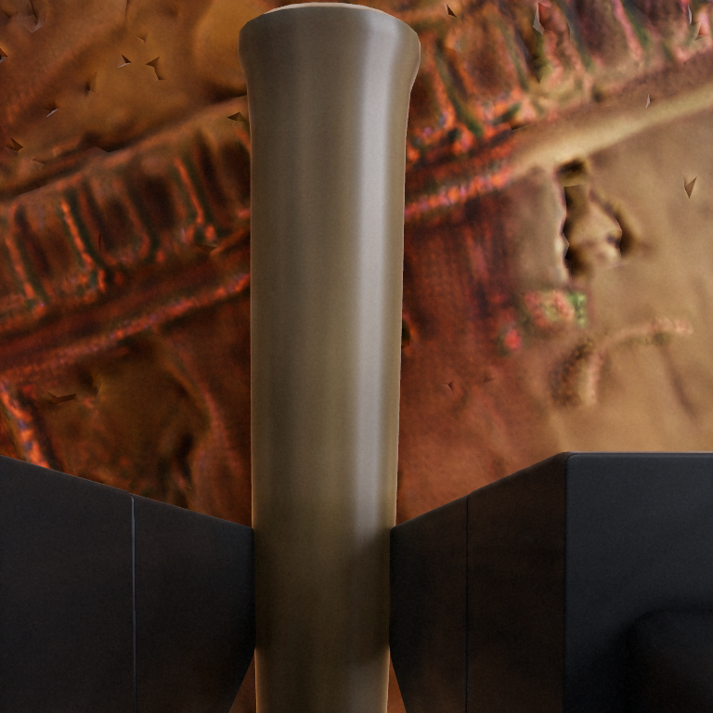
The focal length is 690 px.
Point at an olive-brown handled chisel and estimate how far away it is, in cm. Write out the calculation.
Pixel: (324, 386)
Opposite edges: (250, 357), (400, 357)
Size in the image = 400 - 250 = 150 px
Real size ~ 2.1 cm
Depth = focal length * real size / size in the image = 690 * 2.1 / 150 = 9.7 cm
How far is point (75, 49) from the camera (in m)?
0.116
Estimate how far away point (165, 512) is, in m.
0.066
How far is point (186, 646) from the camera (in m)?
0.071
